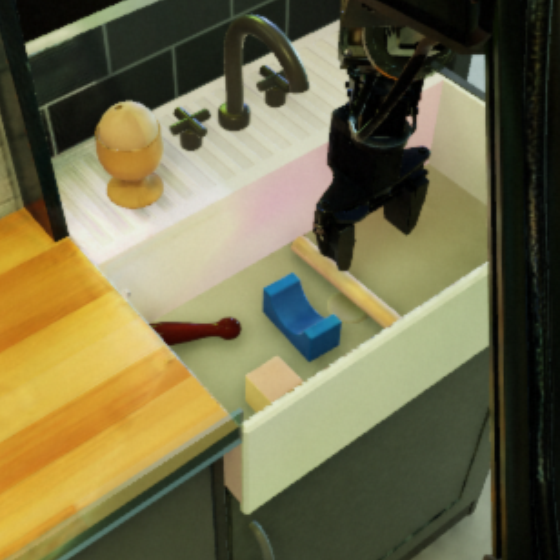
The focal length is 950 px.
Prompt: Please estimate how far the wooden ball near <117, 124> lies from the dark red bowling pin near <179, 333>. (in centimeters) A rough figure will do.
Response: I'd say 17 centimetres.

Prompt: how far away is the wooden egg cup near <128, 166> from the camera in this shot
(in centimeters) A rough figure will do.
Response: Looks like 65 centimetres.

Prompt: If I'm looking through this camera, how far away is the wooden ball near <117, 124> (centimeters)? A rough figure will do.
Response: Its depth is about 64 centimetres.

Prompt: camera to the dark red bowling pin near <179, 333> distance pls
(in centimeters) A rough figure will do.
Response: Approximately 71 centimetres.

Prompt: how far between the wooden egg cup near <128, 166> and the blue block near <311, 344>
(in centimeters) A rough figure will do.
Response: About 19 centimetres, straight-line.

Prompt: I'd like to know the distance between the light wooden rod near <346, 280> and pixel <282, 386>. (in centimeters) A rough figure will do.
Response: I get 12 centimetres.

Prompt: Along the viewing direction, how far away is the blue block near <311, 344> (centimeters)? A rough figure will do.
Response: Around 70 centimetres.

